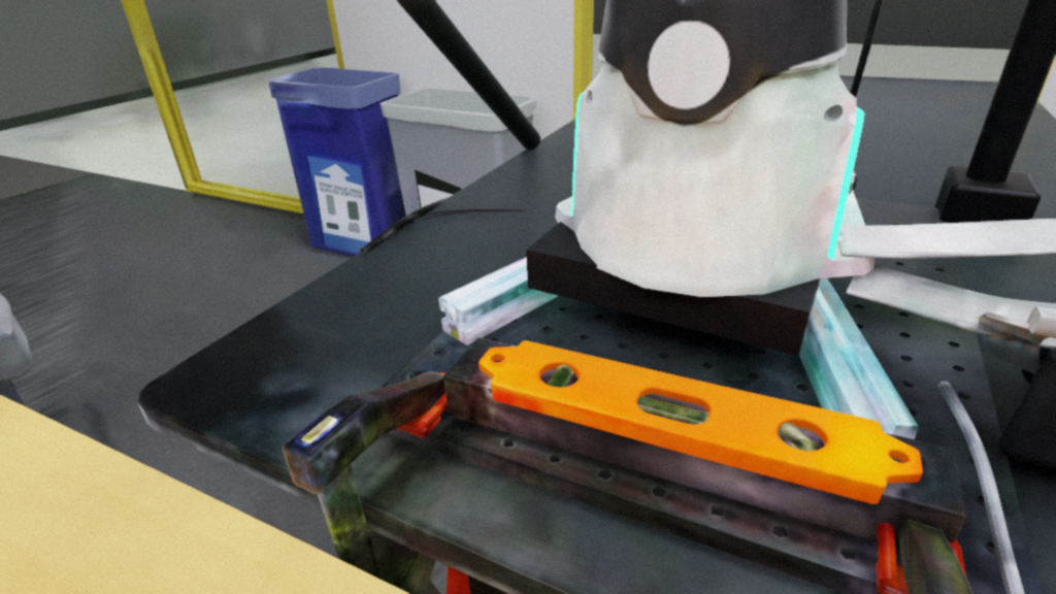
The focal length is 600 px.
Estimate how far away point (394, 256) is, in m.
0.51
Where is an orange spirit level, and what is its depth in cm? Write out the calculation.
Position in the image: (776, 434)
Opposite edges: (459, 358), (965, 507)
Span in pixels = sqrt((965 - 459)^2 + (507 - 358)^2) = 527 px
Actual span: about 22.0 cm
Depth = focal length * actual span / span in pixels = 600 * 22.0 / 527 = 25.0 cm
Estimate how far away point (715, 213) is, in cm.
28.8
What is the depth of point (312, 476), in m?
0.24
